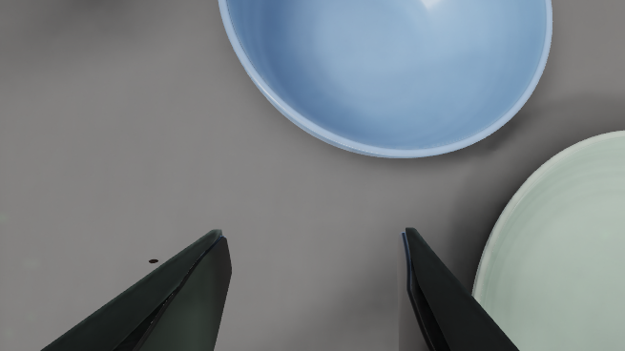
Q1. does pixel x=478, y=2 fall within 8 centimetres of gripper tips
A1. no

Q2. Is the robot's tool lined up with pixel x=522, y=119, allowing 4 centimetres of error?
A2. no

Q3. Suppose you drive the end effector forward by 10 centimetres. Would you still come up short of pixel x=522, y=119?
A3. yes

Q4. In the left-right direction, how far is pixel x=239, y=233 from the fingers? Answer in a sentence.
A4. The left/right gap between the gripper fingers and pixel x=239, y=233 measures 4.7 centimetres to the left.

Q5. please estimate depth for pixel x=239, y=233
Answer in a sentence.
A5. Relative to the camera, pixel x=239, y=233 sits at a depth of 19.9 centimetres.

